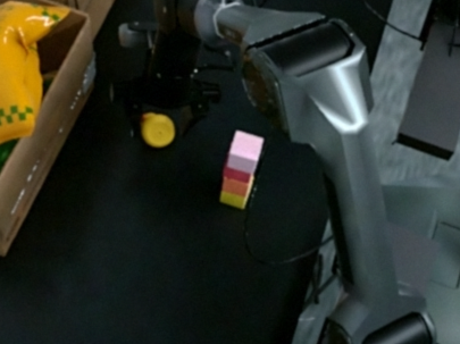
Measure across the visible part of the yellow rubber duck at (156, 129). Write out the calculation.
Real size ~ 4.8 cm
Endpoints: (141, 129), (174, 129)
Size in pixels = 174 - 141 = 33 px
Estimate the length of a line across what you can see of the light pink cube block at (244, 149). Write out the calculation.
Real size ~ 4.6 cm
Endpoints: (239, 170), (249, 135)
Size in pixels = sqrt((249 - 239)**2 + (170 - 135)**2) = 36 px
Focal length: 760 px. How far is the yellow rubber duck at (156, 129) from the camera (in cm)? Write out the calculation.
Depth = focal length * real size / size in pixels = 760 * 4.8 / 33 = 110.5 cm
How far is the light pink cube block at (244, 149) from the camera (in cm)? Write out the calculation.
Depth = focal length * real size / size in pixels = 760 * 4.6 / 36 = 97.1 cm
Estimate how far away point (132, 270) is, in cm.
101.2
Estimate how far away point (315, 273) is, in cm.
185.2
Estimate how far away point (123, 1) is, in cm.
119.8
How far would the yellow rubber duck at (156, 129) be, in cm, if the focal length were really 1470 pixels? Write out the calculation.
Depth = focal length * real size / size in pixels = 1470 * 4.8 / 33 = 213.8 cm
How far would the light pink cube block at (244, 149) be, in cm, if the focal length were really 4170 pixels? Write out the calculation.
Depth = focal length * real size / size in pixels = 4170 * 4.6 / 36 = 532.8 cm
